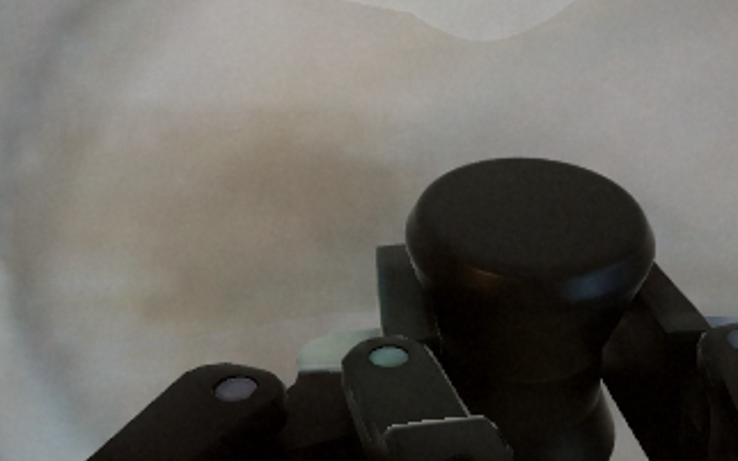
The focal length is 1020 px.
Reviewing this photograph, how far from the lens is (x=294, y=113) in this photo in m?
0.19

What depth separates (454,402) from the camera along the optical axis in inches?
4.48

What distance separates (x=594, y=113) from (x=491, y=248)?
0.204ft

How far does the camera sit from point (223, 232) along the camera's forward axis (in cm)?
19.9

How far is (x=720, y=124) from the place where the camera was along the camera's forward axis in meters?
0.19

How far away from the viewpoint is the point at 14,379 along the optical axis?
8.31 inches

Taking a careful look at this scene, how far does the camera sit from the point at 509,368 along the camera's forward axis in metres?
0.15

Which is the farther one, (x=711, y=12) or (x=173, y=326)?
(x=173, y=326)

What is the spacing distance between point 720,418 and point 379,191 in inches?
3.71

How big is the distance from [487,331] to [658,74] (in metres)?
0.07

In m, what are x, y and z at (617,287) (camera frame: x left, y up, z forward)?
(-0.033, -0.008, 0.137)

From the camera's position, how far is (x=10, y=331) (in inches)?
8.09

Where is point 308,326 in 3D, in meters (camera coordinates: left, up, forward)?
(0.013, -0.020, 0.215)

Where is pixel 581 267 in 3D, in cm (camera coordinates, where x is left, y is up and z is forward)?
(-2.8, -0.5, 13.6)

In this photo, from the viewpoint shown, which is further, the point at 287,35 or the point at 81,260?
the point at 81,260

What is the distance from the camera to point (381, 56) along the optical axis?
0.18m

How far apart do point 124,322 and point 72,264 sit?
0.058 ft

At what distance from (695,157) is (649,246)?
0.06 m

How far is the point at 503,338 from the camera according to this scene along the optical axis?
142mm

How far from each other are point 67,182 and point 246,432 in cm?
9.4
